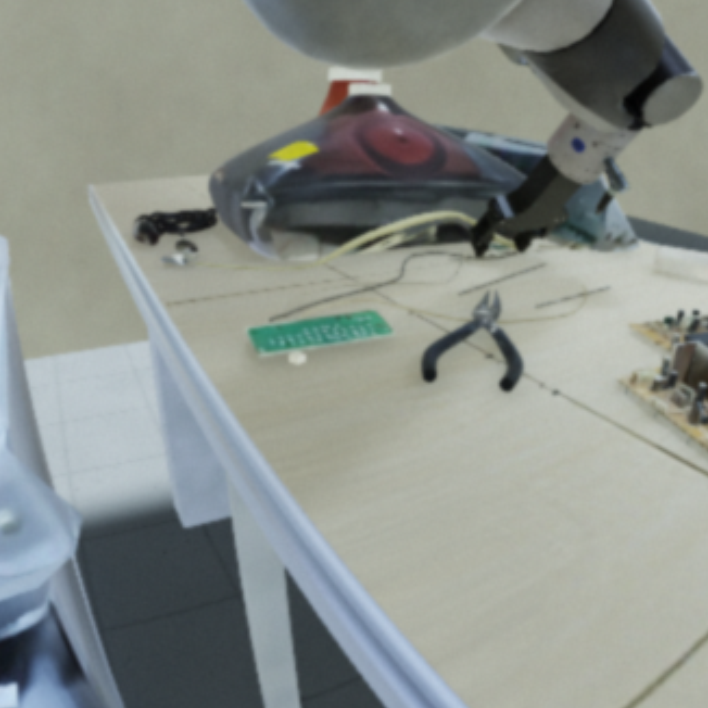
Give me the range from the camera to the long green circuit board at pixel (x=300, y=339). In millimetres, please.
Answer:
383 millimetres
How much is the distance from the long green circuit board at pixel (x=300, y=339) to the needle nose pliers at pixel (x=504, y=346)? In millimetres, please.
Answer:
131 millimetres
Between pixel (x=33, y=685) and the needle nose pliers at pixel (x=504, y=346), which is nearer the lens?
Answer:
the needle nose pliers at pixel (x=504, y=346)
